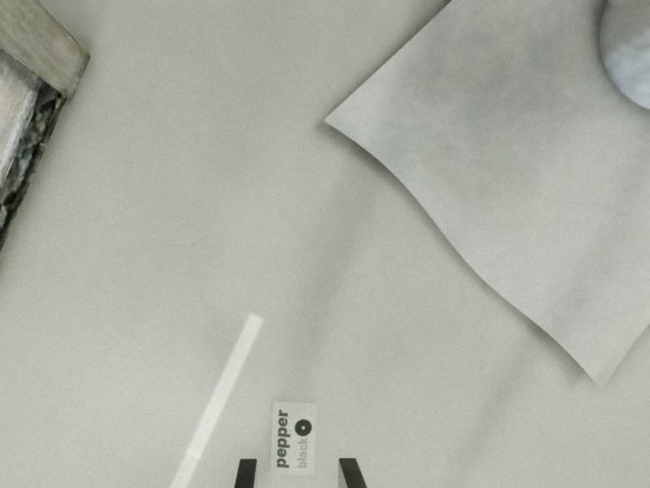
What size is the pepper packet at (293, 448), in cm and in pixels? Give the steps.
True size ≈ 3.7 cm
Edges: (292, 475), (295, 402)
Size in pixels = √((295 − 292)² + (475 − 402)²) = 73 px
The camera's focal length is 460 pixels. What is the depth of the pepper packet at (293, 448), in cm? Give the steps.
Distance = focal length × true size ÷ size in pixels = 460 × 3.7 ÷ 73 = 23.3 cm
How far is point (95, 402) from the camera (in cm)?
23.2
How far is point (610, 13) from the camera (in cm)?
21.1
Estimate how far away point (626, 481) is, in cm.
23.3
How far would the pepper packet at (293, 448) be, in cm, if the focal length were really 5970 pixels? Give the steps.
Distance = focal length × true size ÷ size in pixels = 5970 × 3.7 ÷ 73 = 302.6 cm
